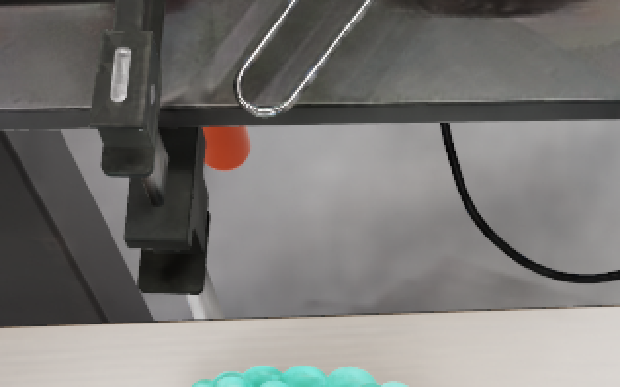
> If you measured straight from the bar clamp at 133,77 to the spot at pixel 300,69 with a ruler, what would you get in metres? Format: JSON
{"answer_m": 0.069}
> If you measured straight from the spot at pixel 542,16 to the spot at pixel 36,274 with a ruler, what would you get in metres? Format: JSON
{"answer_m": 0.445}
> If you measured straight from the spot at pixel 44,272 to the spot at pixel 448,2 with a ruler, what would you get in metres? Format: JSON
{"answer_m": 0.425}
> If you measured straight from the spot at pixel 589,337 to the spot at pixel 531,8 with a ruler, what would you get in metres? Format: JSON
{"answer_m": 0.110}
> Guess how far the bar clamp at 133,77 is from the lens. In metres, please. Format: JSON
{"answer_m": 0.767}
